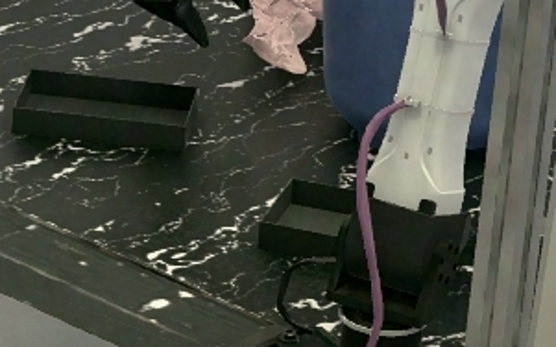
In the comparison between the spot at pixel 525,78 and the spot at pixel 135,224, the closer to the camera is the spot at pixel 525,78.
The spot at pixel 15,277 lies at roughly 2.90 m from the camera.
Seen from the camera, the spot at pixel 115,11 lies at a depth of 3.43 m.
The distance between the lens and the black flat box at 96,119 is 3.14 m.
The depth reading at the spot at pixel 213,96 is 3.27 m.
